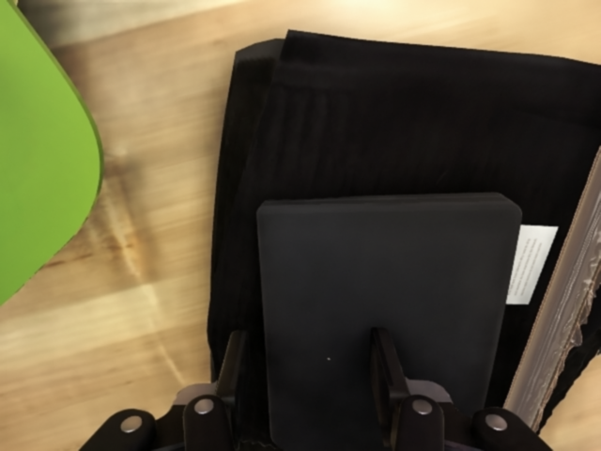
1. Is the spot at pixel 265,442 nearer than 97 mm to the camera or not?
Nope
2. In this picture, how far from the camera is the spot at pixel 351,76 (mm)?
Close to 131 mm.
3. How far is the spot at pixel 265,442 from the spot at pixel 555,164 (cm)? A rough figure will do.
It comes to 18 cm.
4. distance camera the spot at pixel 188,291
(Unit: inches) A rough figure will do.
Around 8 in.
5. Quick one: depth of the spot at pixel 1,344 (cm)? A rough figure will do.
It's 19 cm away.
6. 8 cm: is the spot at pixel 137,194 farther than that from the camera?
Yep
